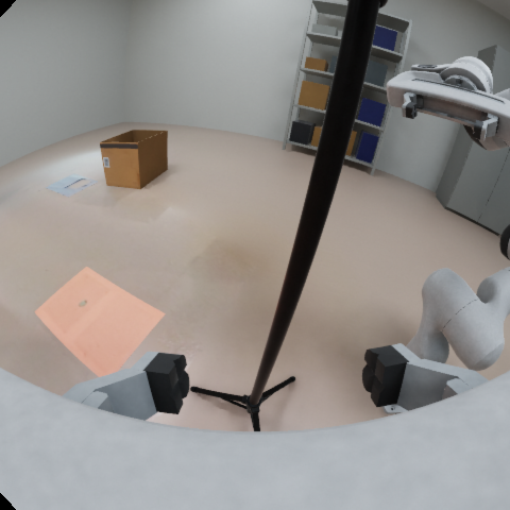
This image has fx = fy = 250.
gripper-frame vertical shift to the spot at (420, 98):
Up by 24 centimetres
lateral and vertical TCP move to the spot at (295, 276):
Right by 2 centimetres, up by 1 centimetre
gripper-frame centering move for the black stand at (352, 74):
Right by 5 centimetres, up by 15 centimetres
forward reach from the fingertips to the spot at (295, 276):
13 centimetres
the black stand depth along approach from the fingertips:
4 centimetres
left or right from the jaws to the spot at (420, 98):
Right
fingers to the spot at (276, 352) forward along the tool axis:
20 centimetres
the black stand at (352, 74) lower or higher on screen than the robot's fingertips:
Higher
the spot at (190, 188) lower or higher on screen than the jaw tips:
Higher
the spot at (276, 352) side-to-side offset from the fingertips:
Right by 1 centimetre
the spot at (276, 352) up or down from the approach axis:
Down
